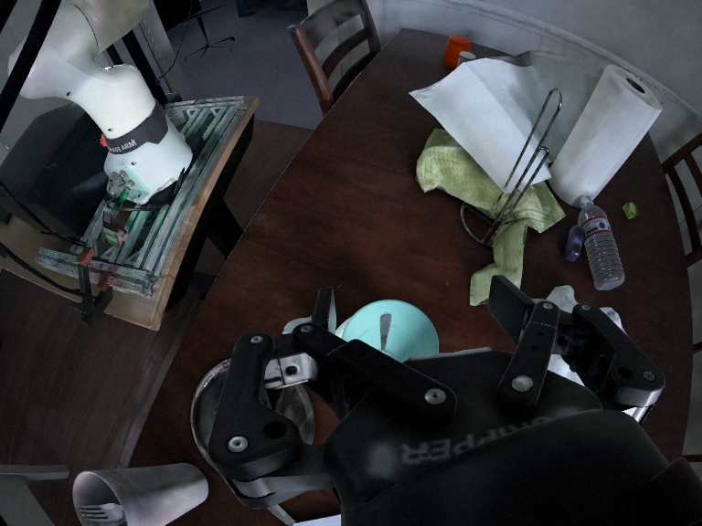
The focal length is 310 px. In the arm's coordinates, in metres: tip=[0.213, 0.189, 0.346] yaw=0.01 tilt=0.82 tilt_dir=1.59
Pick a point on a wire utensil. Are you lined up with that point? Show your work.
Wire utensil: at (553, 89)
Where the gripper would land, going straight down: (384, 356)
Gap right in the picture ≈ 0.218 m
Gap up in the picture ≈ 0.229 m
Picture right, in the arm's axes = (cos(yaw), sin(yaw)) = (cos(0.01), sin(0.01)) = (1.000, 0.010)
Picture up, in the arm's axes = (-sin(yaw), cos(yaw)) = (-0.010, 1.000)
Move = gap right × picture right + gap up × picture up = 0.218 × (1.000, 0.010) + 0.229 × (-0.010, 1.000) = (0.216, 0.231) m
Goal = tip + move = (0.213, 0.189) + (0.216, 0.231) = (0.429, 0.420) m
Distance to move = √(0.216² + 0.231²) = 0.316 m
Lined up (within 0.02 m)? 0.316 ≥ 0.02, so no
